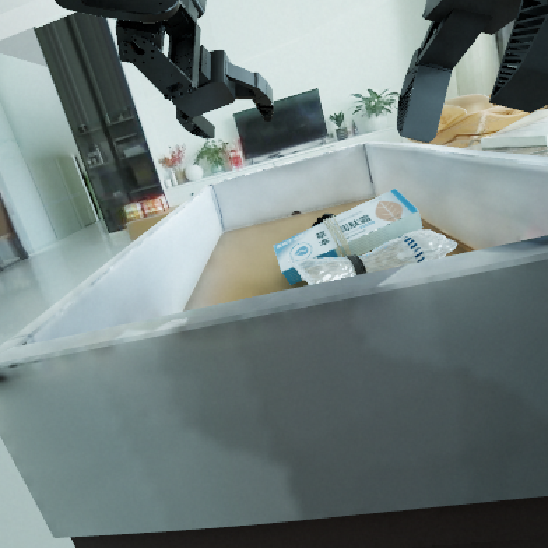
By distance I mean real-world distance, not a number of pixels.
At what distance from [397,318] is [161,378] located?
0.096 meters

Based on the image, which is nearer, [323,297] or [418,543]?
[323,297]

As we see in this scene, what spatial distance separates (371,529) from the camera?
19.3 cm

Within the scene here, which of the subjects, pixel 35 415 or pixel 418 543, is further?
pixel 418 543

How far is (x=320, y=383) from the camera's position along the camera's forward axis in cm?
13.8

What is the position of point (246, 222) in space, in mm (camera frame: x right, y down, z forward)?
(-67, -117, 606)

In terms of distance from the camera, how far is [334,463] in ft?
0.512

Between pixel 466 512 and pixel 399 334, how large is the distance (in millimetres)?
110

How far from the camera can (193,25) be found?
300mm

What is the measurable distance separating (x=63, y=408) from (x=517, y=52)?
0.894 feet

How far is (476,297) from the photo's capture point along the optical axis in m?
0.124

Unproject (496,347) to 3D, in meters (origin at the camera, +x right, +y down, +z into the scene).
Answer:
(0.077, 0.021, 0.133)

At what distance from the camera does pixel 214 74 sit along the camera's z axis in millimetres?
322

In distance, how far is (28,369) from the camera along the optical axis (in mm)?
133

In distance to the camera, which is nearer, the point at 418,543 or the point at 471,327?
the point at 471,327

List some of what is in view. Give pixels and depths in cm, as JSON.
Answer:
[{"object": "thick book", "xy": [536, 136], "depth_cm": 63.7}]

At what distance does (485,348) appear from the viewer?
13.3 centimetres

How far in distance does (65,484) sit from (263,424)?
0.105m
